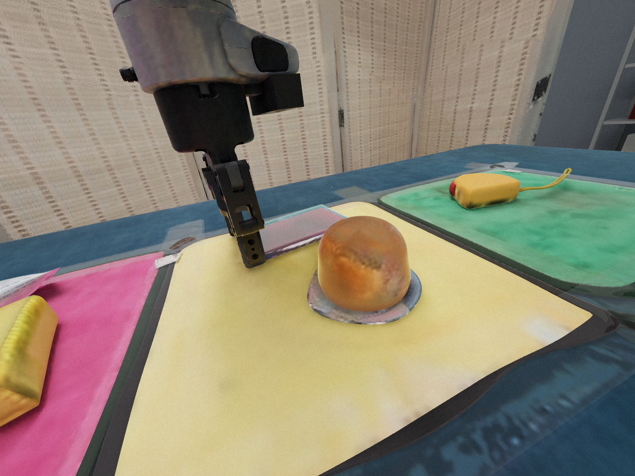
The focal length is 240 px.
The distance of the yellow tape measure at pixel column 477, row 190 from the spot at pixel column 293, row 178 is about 62.4 cm.
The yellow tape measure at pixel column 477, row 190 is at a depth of 29.9 cm.
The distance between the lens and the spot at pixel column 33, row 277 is 22.6 cm.
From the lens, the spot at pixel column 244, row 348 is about 15.9 cm away.
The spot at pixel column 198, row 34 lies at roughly 16.7 cm from the camera.
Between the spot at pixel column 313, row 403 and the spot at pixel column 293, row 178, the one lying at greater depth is the spot at pixel column 293, row 178.
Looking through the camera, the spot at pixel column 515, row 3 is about 62.0 cm away.
